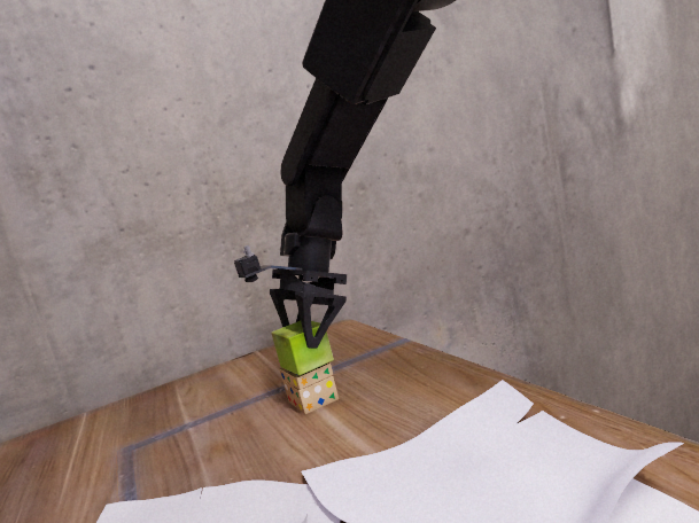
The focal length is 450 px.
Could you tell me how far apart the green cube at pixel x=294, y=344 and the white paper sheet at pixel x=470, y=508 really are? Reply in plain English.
It comes to 0.278 m.
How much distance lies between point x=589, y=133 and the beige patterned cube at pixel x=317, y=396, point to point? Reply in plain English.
About 1.054 m.
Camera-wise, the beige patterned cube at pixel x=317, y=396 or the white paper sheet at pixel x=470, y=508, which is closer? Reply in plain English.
The closer one is the white paper sheet.
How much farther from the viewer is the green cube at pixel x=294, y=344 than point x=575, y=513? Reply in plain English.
It's 0.210 m farther away.
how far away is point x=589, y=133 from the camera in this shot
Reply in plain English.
Looks like 1.302 m.
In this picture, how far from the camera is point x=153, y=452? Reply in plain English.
That's 0.562 m.
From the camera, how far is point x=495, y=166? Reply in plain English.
Estimated at 1.170 m.
